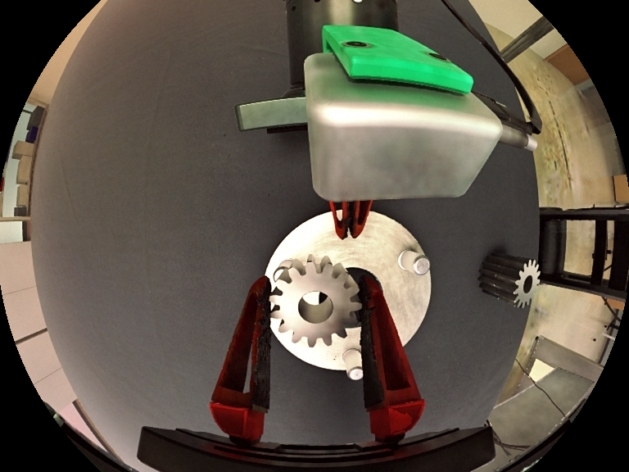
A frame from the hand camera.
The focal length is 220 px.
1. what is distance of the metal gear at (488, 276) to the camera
15.7 centimeters
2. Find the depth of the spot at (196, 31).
15.6 centimeters
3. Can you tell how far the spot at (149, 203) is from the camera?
16.8 centimeters
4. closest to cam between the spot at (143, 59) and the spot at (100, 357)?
the spot at (143, 59)
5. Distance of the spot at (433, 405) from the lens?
17.7 centimeters
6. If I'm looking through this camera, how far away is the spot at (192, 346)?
17.5 centimeters
